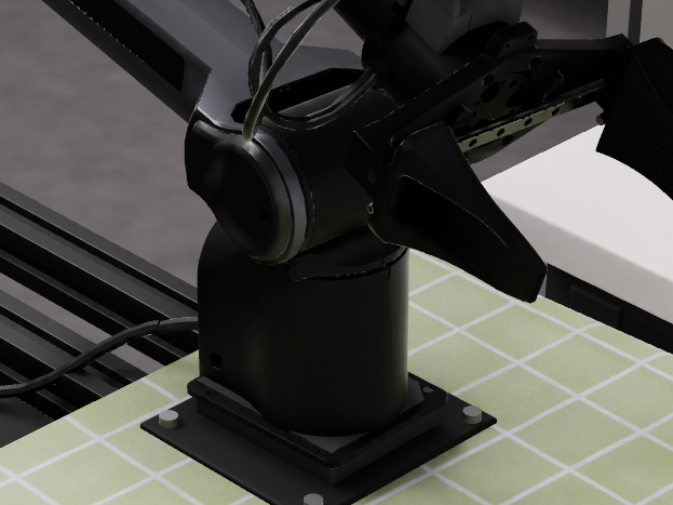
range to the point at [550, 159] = 5.4 feet
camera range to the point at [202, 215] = 10.3 feet
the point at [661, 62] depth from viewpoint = 4.1 feet
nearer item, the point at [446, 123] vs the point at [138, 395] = The point at [446, 123]
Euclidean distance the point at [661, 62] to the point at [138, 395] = 1.1 feet
